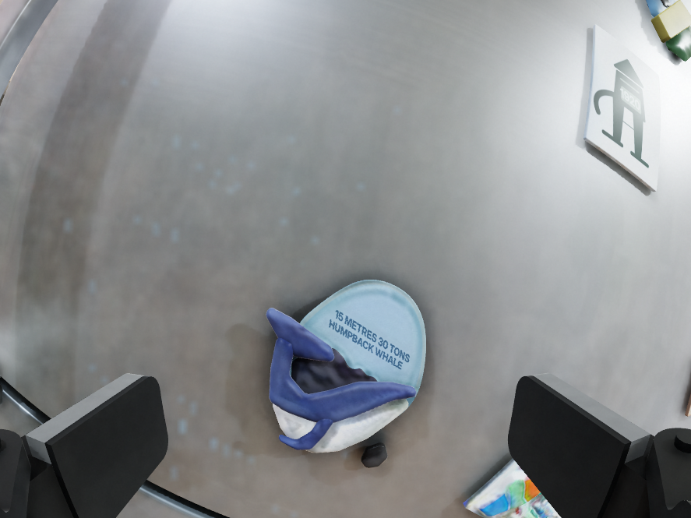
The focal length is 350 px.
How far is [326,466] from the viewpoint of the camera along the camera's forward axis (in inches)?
5.27

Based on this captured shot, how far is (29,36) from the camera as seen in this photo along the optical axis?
9.0 centimetres

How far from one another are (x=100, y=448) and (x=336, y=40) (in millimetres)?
158

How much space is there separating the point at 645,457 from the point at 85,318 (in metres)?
0.196

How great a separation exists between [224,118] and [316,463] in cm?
15.2

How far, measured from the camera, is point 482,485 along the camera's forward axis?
136mm

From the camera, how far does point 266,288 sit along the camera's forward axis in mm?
131

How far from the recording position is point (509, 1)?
0.425 feet

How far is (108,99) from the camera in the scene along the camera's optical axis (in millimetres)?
128

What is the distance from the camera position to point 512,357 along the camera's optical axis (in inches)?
5.28

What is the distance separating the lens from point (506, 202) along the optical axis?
0.434 ft

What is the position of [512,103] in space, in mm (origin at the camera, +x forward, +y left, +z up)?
(131, -74, 69)

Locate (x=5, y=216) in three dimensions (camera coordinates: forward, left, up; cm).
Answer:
(12.8, 19.2, 2.5)

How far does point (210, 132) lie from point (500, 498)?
20.9 cm

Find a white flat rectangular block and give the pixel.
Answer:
(614, 133)
